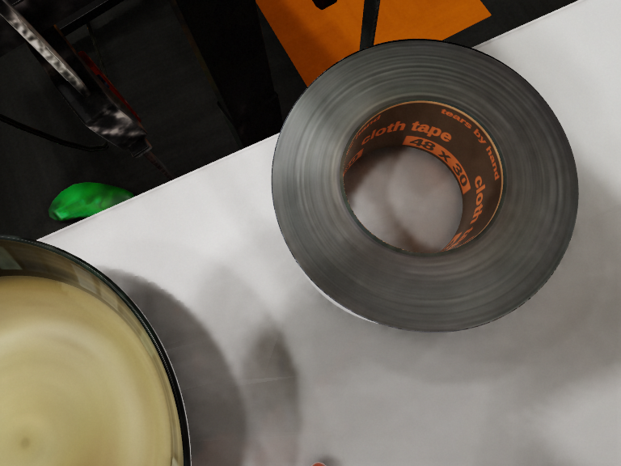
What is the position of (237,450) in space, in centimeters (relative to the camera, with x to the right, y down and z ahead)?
(-4.0, 11.8, 18.8)

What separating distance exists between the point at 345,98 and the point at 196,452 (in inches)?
8.02

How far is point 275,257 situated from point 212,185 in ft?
0.201

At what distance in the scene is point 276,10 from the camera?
3.584 ft

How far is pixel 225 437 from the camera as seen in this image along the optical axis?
0.190 metres

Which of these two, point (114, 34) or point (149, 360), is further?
point (114, 34)

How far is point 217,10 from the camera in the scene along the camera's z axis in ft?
1.005

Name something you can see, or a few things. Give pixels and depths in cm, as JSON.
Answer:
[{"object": "grey tape roll", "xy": [521, 235], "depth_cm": 15.9}]

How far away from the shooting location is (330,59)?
105.2 cm

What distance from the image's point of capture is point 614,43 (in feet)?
0.760

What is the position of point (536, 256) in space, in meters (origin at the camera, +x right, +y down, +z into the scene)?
(0.102, 0.010, 0.157)

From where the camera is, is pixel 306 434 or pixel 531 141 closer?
pixel 531 141

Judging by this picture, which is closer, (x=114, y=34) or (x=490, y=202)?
(x=490, y=202)

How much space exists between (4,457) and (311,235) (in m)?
0.192

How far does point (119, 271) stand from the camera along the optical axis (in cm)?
21.0

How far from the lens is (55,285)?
174 mm

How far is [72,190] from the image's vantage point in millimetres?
964

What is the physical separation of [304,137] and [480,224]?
0.097 m
